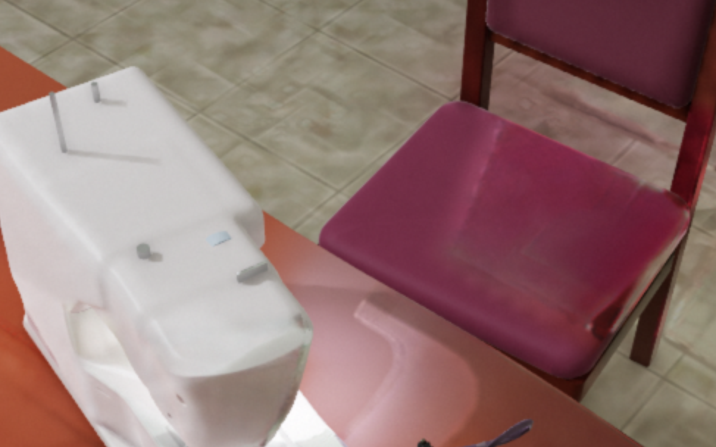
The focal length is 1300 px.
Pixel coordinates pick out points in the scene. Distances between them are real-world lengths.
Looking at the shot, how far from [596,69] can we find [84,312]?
3.523 feet

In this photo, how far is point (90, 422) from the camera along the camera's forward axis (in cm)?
124.0

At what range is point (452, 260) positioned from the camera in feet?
6.344

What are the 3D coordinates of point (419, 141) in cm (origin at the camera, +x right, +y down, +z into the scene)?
(10.1, -13.2, 212.3)

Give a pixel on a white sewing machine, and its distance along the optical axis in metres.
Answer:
[106, 296], 1.019 metres

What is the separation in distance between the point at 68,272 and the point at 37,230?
5.2cm

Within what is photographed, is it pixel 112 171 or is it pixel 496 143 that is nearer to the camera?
pixel 112 171

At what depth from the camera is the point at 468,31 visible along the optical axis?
2120 mm

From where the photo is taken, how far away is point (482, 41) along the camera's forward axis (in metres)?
2.115

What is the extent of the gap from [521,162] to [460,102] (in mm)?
178

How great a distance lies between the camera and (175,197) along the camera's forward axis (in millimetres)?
1052

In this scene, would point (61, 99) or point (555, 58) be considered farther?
point (555, 58)

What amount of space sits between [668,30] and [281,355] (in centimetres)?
109.6

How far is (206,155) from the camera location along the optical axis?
1.091 metres

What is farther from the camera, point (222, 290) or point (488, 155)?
point (488, 155)

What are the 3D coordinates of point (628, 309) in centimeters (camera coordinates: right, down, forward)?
(40.1, 12.7, 190.1)

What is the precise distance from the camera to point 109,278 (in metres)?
1.000

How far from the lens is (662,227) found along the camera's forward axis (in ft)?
6.525
